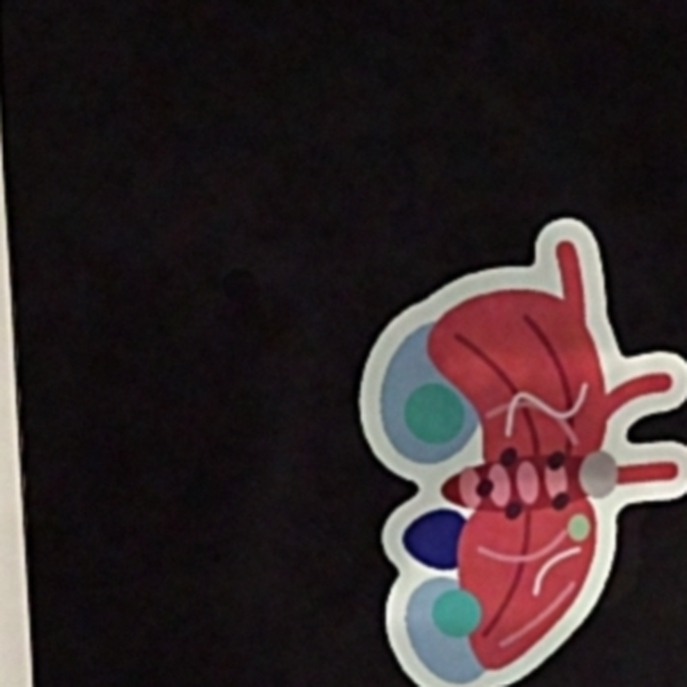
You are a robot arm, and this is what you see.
Pixel (570, 106) is at a depth of 124 mm.
Pixel (575, 469) is at a depth of 127 mm.
Pixel (269, 269) has a depth from the camera of 126 mm.
In camera coordinates, pixel (566, 458) has a depth of 127 mm.
From pixel (269, 269) to pixel (575, 469) it is 38 mm.
The estimated depth of pixel (352, 134) from the camera is 125 mm.
A string stretched from pixel (279, 148) to pixel (352, 134) would measure 7 mm.
The vector from pixel (228, 587) to pixel (570, 106) has a length of 61 mm.
